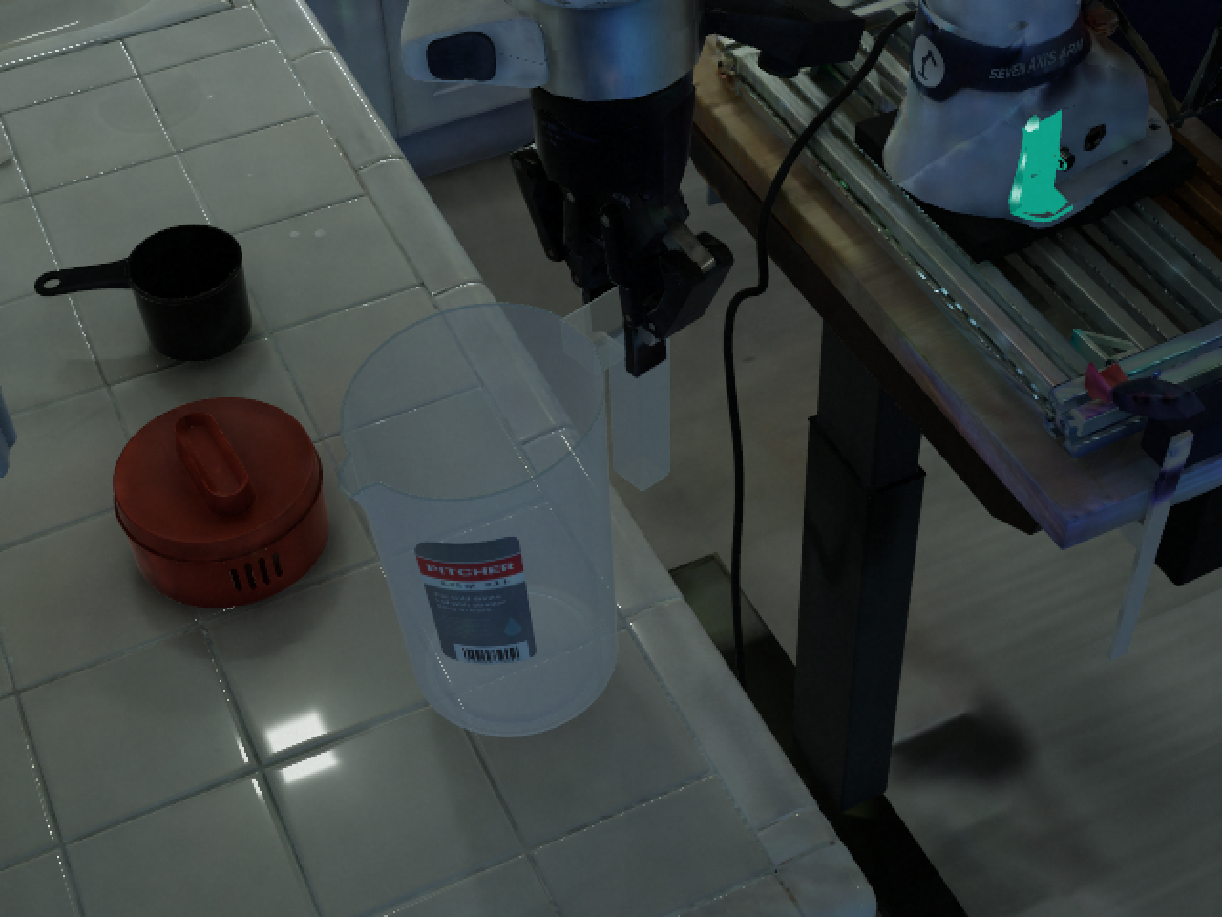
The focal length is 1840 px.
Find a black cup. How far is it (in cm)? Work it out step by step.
Pixel: (174, 302)
Endpoints: (131, 251), (171, 359)
Size in pixels = √((171 - 131)² + (359 - 251)²) = 115 px
Real size ≈ 7.5 cm
Distance = focal length × real size / size in pixels = 1840 × 7.5 / 115 = 120.0 cm
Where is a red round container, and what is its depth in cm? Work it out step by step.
Pixel: (184, 518)
Endpoints: (205, 399), (235, 607)
Size in pixels = √((235 - 205)² + (607 - 399)²) = 210 px
Real size ≈ 13.2 cm
Distance = focal length × real size / size in pixels = 1840 × 13.2 / 210 = 115.7 cm
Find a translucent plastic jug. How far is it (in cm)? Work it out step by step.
Pixel: (463, 384)
Endpoints: (504, 301), (504, 736)
Size in pixels = 736 - 301 = 435 px
Real size ≈ 23.0 cm
Distance = focal length × real size / size in pixels = 1840 × 23.0 / 435 = 97.3 cm
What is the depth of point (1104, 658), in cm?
217.3
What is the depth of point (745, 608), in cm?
212.4
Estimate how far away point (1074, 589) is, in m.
2.245
